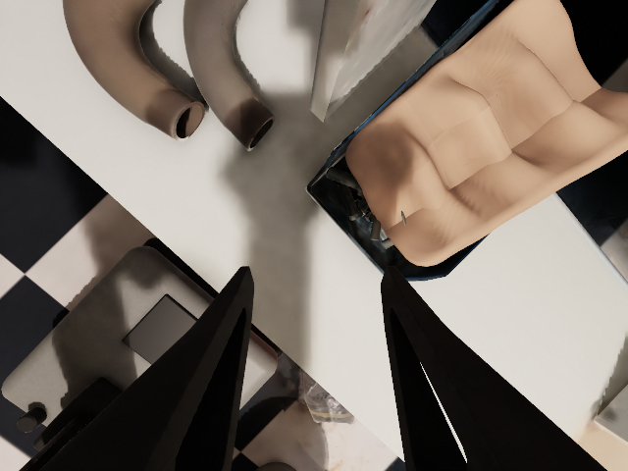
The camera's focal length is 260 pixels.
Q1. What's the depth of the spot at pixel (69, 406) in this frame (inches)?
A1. About 20.9 in.

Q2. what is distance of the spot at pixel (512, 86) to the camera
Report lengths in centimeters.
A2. About 15.3 cm.

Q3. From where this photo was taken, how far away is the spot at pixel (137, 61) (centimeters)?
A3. About 17.4 cm.

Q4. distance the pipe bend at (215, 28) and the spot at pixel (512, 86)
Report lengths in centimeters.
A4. About 19.5 cm.

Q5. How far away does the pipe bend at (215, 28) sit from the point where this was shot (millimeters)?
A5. About 183 mm.

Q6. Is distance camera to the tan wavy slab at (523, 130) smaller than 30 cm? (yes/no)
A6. Yes.

